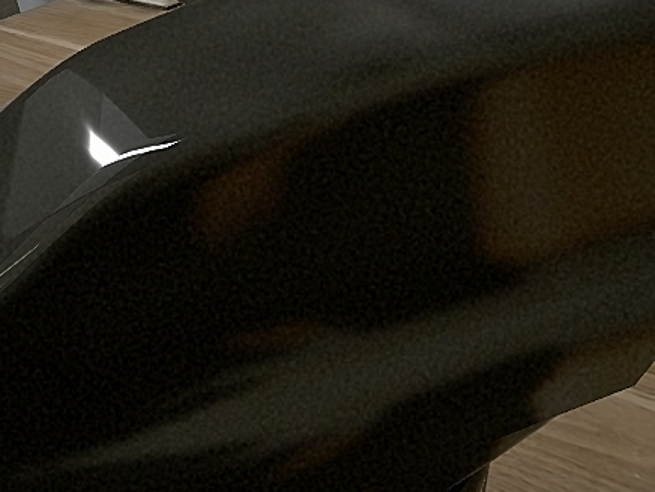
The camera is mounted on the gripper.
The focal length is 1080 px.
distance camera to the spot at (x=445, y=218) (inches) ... 3
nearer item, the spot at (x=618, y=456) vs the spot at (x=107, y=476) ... spot at (x=107, y=476)
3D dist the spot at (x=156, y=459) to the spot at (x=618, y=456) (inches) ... 15
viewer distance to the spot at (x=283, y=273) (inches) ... 3
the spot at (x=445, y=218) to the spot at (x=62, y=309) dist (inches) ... 1
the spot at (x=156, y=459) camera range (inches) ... 3
